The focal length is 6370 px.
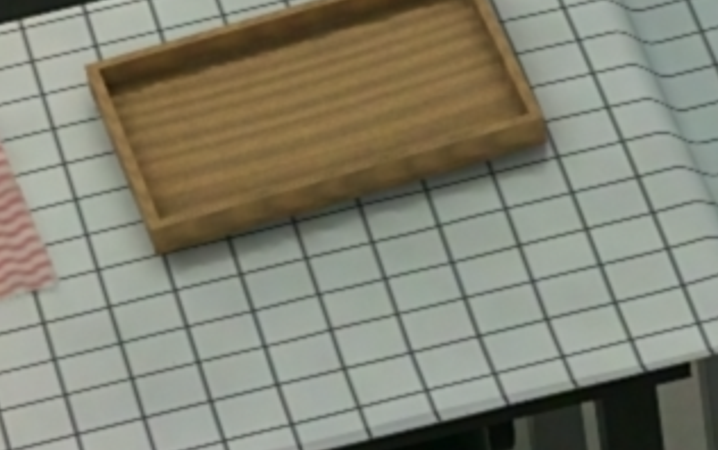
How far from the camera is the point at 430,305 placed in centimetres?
441.5

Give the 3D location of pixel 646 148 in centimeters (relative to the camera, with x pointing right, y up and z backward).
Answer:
(20.3, 5.4, -450.5)

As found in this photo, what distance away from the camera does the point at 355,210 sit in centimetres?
449.5

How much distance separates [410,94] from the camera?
179.82 inches

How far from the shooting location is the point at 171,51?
4612 millimetres

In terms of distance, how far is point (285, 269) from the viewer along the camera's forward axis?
14.634 ft

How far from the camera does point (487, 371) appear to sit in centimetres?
435.9

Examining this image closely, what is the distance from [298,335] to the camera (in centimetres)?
440.9

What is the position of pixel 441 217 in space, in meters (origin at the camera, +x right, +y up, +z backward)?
(0.058, 0.006, -4.480)

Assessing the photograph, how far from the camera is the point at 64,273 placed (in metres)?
4.484

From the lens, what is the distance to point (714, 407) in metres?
4.985

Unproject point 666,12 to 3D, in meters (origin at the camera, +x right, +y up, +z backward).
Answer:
(0.224, 0.155, -4.641)
